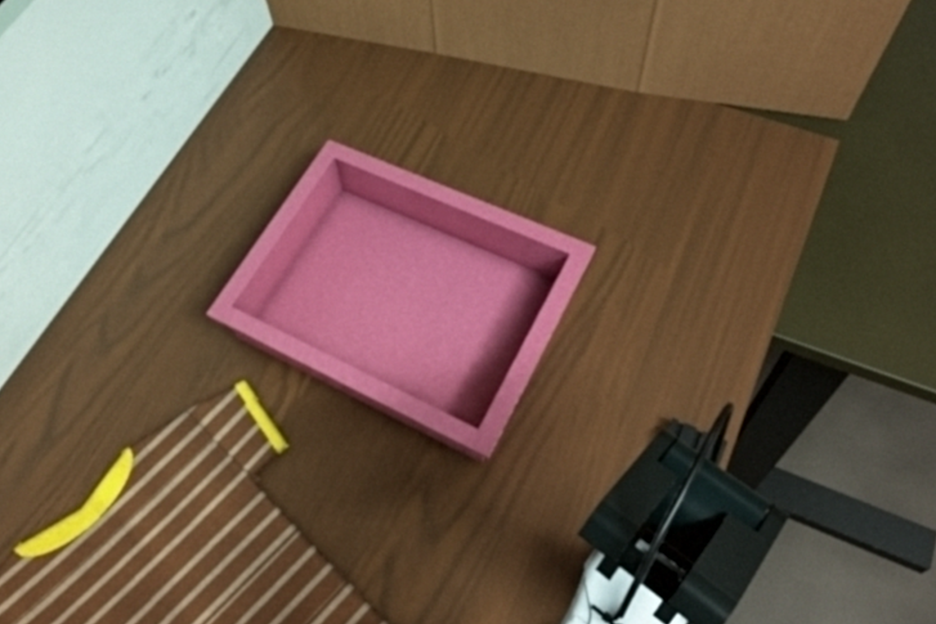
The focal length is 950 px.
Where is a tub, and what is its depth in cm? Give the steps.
Pixel: (357, 257)
Opposite edges: (273, 219), (540, 355)
Span in pixels = sqrt((540 - 273)**2 + (355 - 219)**2) = 300 px
Actual span ~ 36.4 cm
Depth = focal length * actual span / span in pixels = 950 * 36.4 / 300 = 115.3 cm
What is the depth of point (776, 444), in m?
1.486
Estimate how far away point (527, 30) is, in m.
1.284
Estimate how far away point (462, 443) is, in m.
0.996
